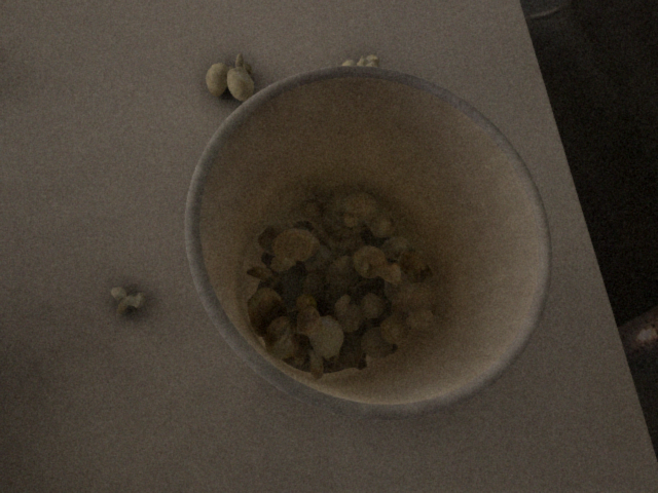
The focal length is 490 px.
depth of pixel (x=351, y=410): 0.102 meters
Euclidean distance pixel (x=76, y=480) to pixel (x=348, y=421): 0.110 meters
range pixel (x=81, y=254) to pixel (x=57, y=282): 0.016 meters
pixel (x=625, y=428) vs pixel (x=16, y=389) nearer camera: Pixel (x=16, y=389)
